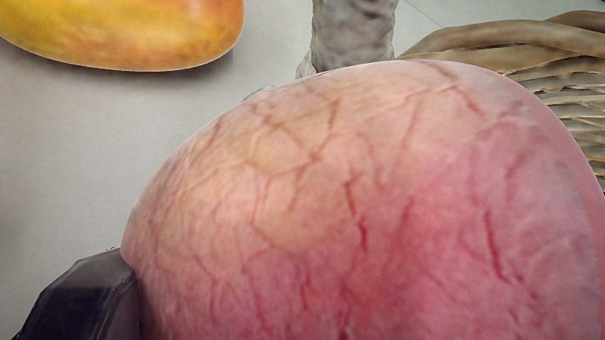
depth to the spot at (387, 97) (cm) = 7.2
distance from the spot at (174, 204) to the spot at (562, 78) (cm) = 13.3
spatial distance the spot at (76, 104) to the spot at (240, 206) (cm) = 24.1
